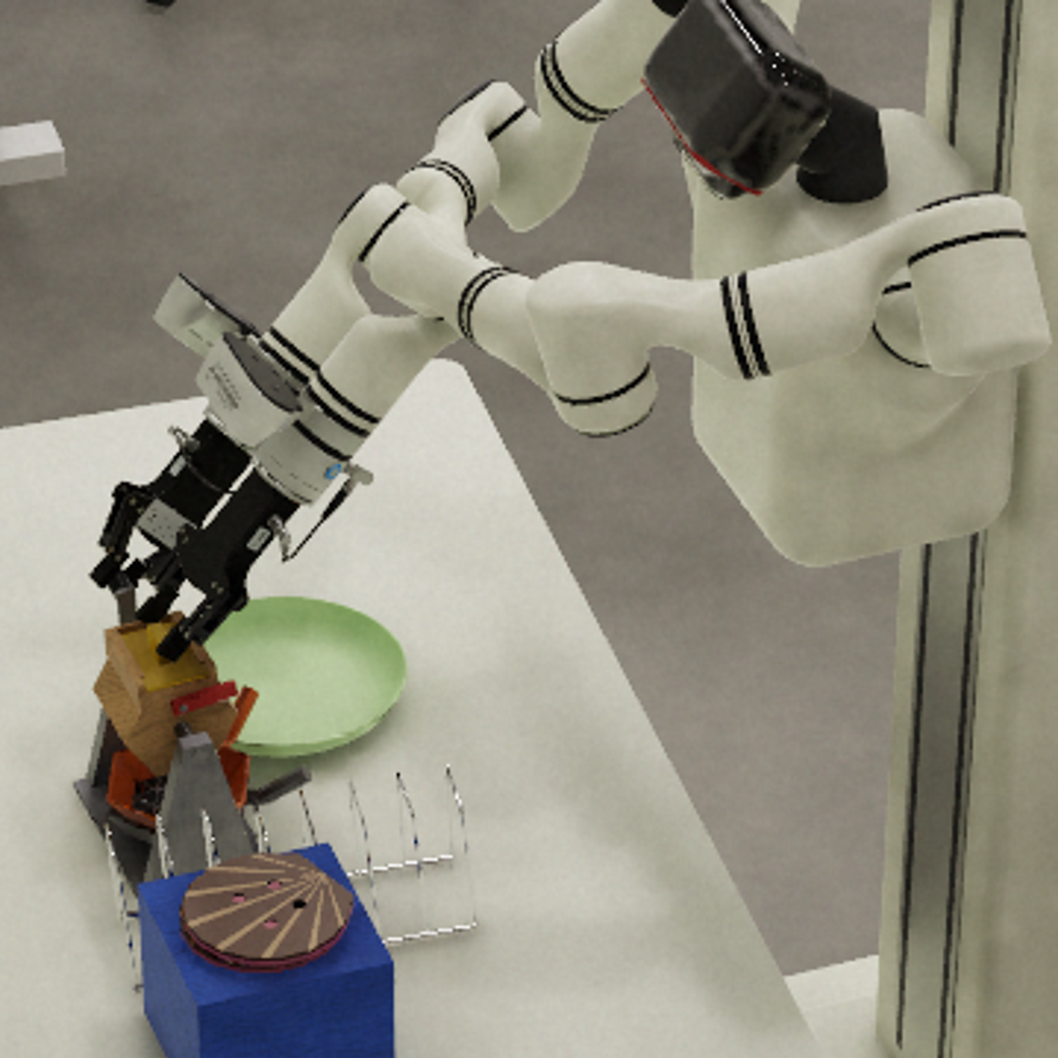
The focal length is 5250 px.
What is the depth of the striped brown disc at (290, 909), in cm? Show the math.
True size ≈ 11.6 cm
Opposite edges: (182, 909), (351, 909)
Size in pixels = 351 − 182 = 169 px
Depth = focal length × true size / size in pixels = 5250 × 11.6 / 169 = 360.4 cm
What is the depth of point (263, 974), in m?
3.558
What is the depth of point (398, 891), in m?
3.812
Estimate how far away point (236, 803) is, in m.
3.840
